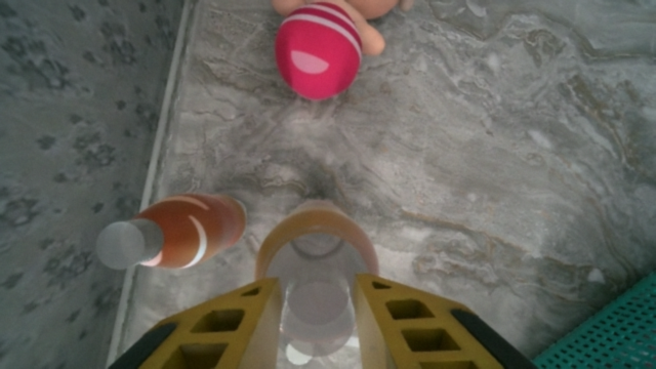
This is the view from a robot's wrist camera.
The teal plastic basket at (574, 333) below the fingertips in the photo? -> Yes.
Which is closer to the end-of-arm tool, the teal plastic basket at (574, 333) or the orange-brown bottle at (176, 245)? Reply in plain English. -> Closest is the orange-brown bottle.
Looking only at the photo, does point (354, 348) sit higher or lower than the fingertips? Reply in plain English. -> Point (354, 348) is lower in the photo.
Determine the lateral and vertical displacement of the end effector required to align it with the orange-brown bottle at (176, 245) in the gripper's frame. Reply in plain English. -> Move 88 mm left and 25 mm down.
